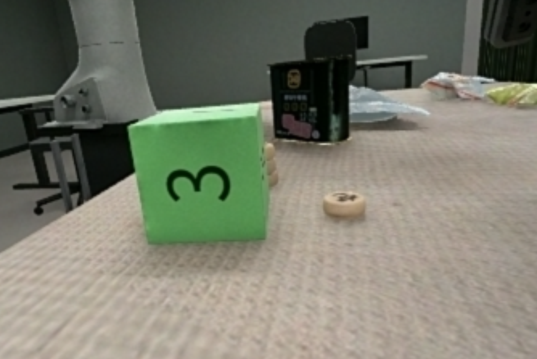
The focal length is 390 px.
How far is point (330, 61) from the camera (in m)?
0.39
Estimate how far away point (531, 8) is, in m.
0.22
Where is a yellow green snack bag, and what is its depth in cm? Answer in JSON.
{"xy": [502, 95], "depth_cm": 57.1}
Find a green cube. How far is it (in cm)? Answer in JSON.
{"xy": [192, 156], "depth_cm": 20.0}
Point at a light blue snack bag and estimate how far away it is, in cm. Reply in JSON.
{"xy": [436, 86], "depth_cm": 67.4}
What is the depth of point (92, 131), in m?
0.70
